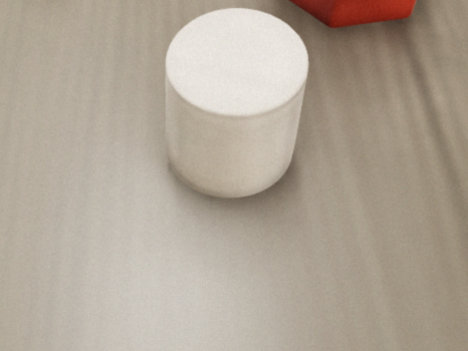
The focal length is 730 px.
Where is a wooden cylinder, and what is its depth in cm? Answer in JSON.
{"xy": [237, 130], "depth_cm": 14.0}
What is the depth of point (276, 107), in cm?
13.8
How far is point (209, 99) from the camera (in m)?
0.139
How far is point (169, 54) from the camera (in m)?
0.147
